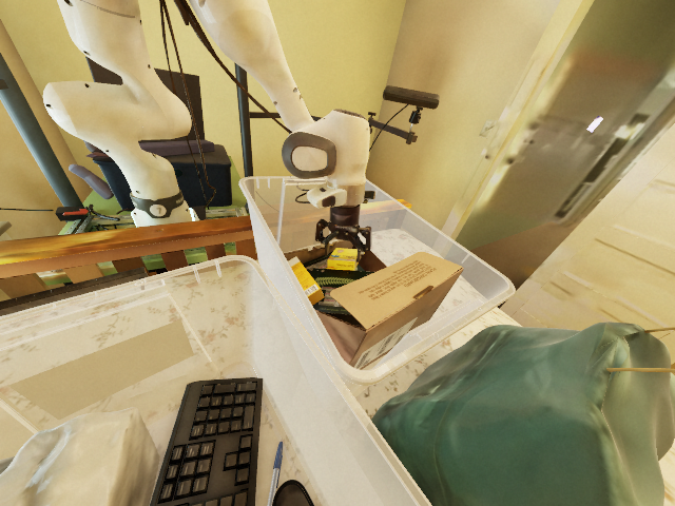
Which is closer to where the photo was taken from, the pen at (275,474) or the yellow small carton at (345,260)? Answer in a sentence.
Between the yellow small carton at (345,260) and the pen at (275,474), the nearer to the camera turns out to be the pen.

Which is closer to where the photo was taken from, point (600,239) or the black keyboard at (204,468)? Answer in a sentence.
Between the black keyboard at (204,468) and point (600,239), the nearer to the camera turns out to be the black keyboard at (204,468).

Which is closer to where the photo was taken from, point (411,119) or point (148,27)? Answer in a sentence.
Between point (148,27) and point (411,119), the nearer to the camera turns out to be point (411,119).

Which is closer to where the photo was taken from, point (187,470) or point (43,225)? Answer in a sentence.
Between point (43,225) and point (187,470), the nearer to the camera turns out to be point (187,470).

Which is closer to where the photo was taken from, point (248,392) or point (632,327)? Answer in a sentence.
Between point (632,327) and point (248,392), the nearer to the camera turns out to be point (632,327).

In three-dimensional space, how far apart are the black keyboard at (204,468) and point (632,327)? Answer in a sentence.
The 3D distance between the black keyboard at (204,468) and point (632,327) comes to 532 mm.

